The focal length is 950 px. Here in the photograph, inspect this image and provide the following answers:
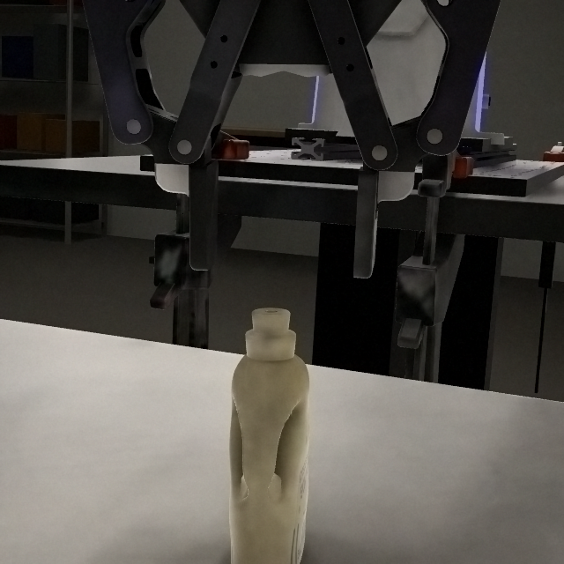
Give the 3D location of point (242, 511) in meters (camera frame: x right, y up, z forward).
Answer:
(-0.013, -0.078, 0.321)

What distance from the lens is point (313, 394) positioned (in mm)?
565

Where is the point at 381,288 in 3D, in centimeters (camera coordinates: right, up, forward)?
(8.4, -0.6, 80.0)

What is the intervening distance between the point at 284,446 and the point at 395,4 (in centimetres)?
15.4

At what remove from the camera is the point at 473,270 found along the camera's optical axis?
1372 mm

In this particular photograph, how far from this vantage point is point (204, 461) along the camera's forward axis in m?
0.449

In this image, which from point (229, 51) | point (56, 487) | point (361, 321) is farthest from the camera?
point (361, 321)

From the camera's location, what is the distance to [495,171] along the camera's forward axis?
76.5cm

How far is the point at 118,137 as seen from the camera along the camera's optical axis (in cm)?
32.6

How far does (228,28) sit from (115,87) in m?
0.045

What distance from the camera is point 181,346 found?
0.663 metres

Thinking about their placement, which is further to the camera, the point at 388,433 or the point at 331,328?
the point at 331,328

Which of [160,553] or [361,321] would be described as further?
[361,321]

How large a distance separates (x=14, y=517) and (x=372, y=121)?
0.212m

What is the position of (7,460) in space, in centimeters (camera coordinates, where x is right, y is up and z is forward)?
(-12.7, -8.3, 43.9)

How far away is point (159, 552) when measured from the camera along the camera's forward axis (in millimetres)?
355

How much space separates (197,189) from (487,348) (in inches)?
43.86

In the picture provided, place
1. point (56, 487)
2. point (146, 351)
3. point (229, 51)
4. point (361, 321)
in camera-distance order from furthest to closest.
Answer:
point (361, 321)
point (146, 351)
point (56, 487)
point (229, 51)

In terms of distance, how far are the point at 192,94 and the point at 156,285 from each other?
38.8 cm

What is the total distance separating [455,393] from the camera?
581 mm

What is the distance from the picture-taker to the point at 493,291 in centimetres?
137.7

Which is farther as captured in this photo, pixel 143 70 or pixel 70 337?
pixel 70 337

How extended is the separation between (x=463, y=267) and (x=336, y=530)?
3.385ft
